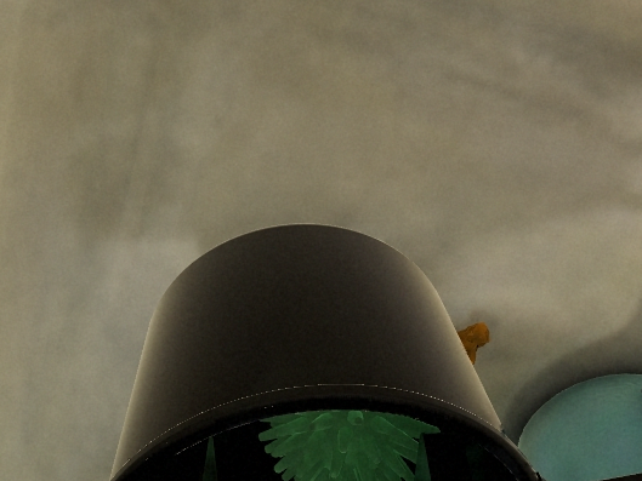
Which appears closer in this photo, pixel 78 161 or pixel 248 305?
pixel 248 305

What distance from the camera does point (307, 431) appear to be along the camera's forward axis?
14.5cm

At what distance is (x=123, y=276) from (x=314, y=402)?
134mm

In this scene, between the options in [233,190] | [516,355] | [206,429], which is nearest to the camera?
[206,429]

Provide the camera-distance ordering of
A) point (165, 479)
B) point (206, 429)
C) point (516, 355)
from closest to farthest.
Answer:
point (206, 429) < point (165, 479) < point (516, 355)

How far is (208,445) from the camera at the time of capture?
125 millimetres

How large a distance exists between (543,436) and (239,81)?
15.9cm

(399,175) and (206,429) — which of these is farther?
(399,175)

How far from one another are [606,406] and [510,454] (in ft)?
0.48

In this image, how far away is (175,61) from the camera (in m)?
0.19

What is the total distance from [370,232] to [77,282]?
0.293 feet

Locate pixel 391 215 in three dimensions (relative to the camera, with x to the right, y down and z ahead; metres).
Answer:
(0.021, -0.008, 0.216)

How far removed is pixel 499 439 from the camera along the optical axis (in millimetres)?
105

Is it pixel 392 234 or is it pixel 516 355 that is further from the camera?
pixel 516 355

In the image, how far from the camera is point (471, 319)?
23.7 cm

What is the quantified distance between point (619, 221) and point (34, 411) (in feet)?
0.64

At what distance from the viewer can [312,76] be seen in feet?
0.63

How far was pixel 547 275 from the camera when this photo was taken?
230 mm

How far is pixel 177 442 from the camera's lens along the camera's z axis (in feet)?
0.33

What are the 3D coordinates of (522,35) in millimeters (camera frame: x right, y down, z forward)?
(52, -52, 183)

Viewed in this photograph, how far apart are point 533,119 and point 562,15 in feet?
0.12

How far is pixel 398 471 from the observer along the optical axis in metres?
0.14

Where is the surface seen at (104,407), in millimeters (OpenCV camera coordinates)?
(-75, 58, 243)
